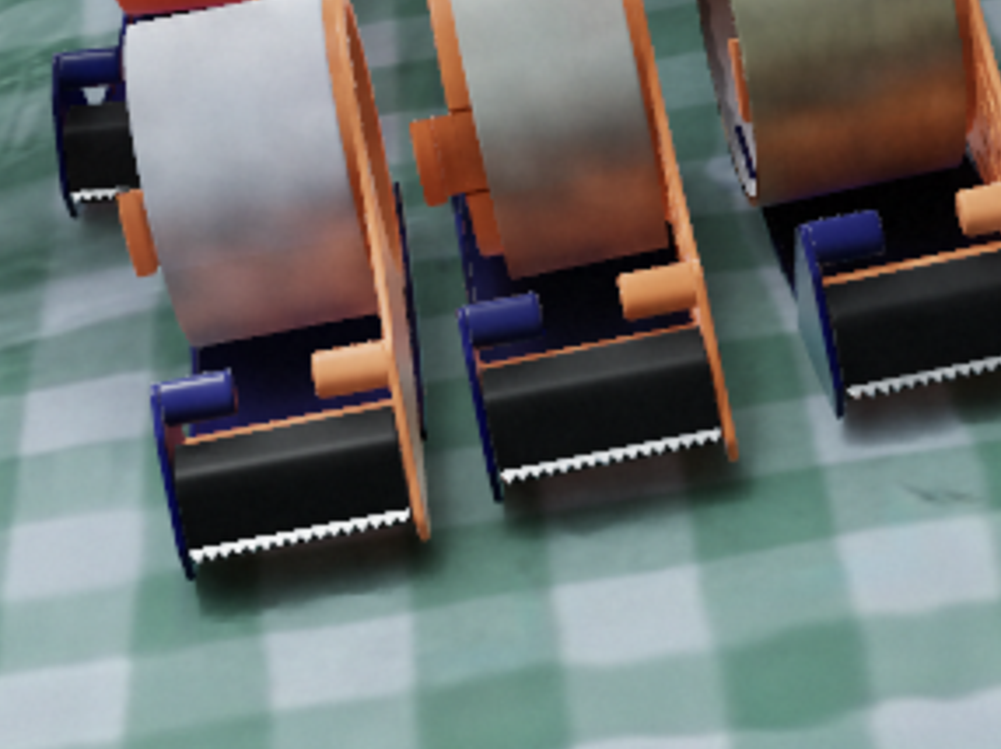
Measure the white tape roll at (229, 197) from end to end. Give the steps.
Physical size ≈ 8.0 cm
Edges: (220, 7), (274, 332)
Apparent size = √((274 − 220)² + (332 − 7)²) = 329 px
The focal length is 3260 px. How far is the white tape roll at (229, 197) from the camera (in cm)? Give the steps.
Depth = focal length × physical size / apparent size = 3260 × 8.0 / 329 = 79.3 cm
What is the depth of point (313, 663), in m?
0.72
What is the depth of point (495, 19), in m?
0.77
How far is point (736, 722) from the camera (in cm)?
67.4
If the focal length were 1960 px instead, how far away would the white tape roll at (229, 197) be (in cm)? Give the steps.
Depth = focal length × physical size / apparent size = 1960 × 8.0 / 329 = 47.7 cm
